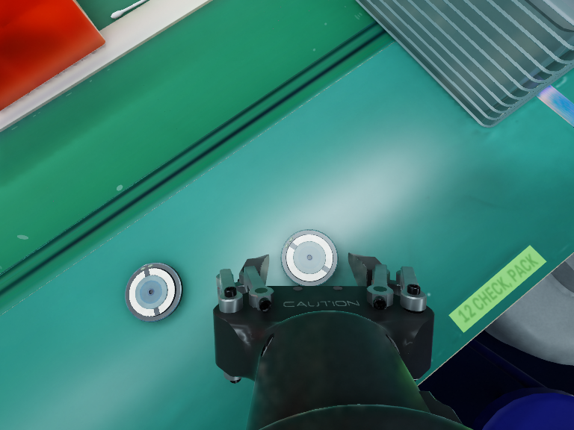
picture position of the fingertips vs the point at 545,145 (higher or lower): lower
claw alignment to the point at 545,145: right 0.226 metres, then up 0.096 metres
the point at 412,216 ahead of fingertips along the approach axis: 0.027 metres
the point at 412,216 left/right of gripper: right
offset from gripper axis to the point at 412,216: right 0.097 metres, then up 0.031 metres
